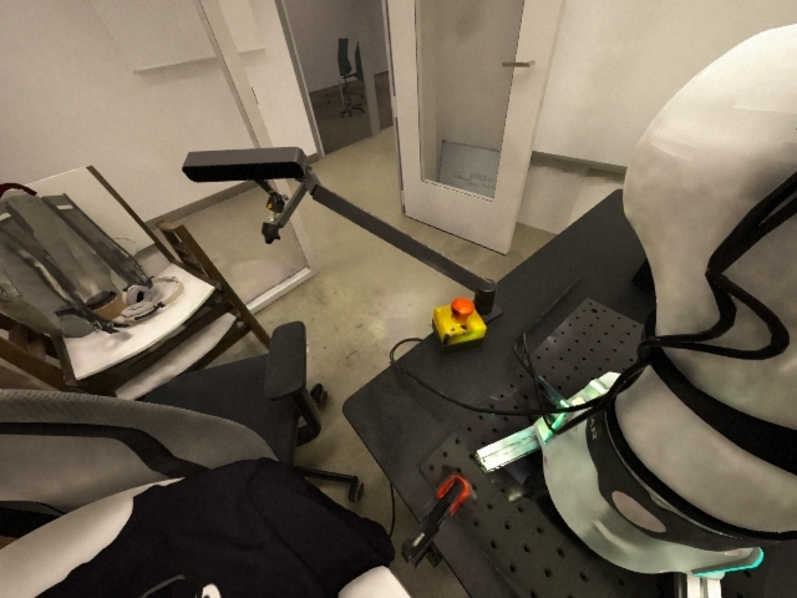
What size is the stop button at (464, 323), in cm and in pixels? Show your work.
Actual size ≈ 9.0 cm
Edges: (435, 336), (480, 317)
Size in the image = √((480 - 435)² + (336 - 317)²) = 49 px
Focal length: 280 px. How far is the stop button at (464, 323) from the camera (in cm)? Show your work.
Depth = focal length × actual size / size in the image = 280 × 9.0 / 49 = 51.4 cm
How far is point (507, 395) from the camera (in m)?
0.441
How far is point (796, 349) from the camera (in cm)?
12.2
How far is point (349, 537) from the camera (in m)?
0.373
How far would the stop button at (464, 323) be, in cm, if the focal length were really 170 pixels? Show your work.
Depth = focal length × actual size / size in the image = 170 × 9.0 / 49 = 31.2 cm
